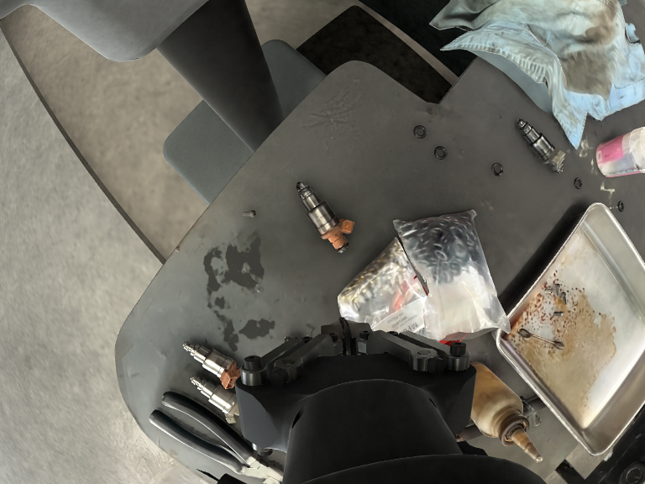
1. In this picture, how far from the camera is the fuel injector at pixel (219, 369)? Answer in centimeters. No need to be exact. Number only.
31
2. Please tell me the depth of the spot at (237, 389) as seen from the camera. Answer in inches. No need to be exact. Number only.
4
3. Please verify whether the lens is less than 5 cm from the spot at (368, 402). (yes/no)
No.
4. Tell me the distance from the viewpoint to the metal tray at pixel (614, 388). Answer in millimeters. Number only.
298
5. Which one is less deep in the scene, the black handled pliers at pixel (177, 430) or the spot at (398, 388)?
spot at (398, 388)
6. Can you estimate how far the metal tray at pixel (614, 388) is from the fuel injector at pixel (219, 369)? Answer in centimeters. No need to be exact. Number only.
50
